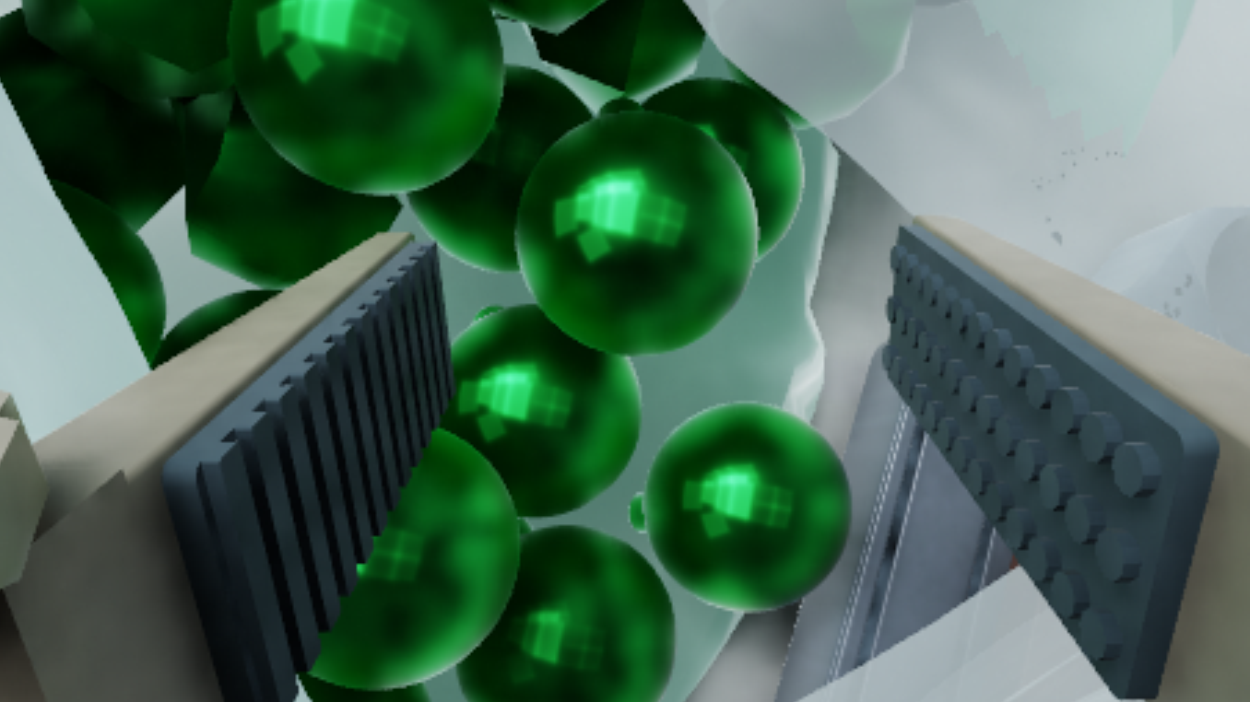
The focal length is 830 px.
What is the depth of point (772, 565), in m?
0.136
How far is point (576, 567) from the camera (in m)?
0.131
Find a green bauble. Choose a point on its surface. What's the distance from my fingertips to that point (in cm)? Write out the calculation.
Where the fingertips would meet: at (664, 301), depth ≈ 10.2 cm
Green bauble: at (615, 266), depth ≈ 11.4 cm
Ahead = object depth − fingertip depth = 11.4 − 10.2 = 1.2 cm
Right of the fingertips ≈ -0.6 cm
Down from the fingertips ≈ -0.6 cm
Total distance = √(ahead² + right² + down²) = √(1.2² + (-0.6)² + (-0.6)²) = 1.5 cm
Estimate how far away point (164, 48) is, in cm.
11.6
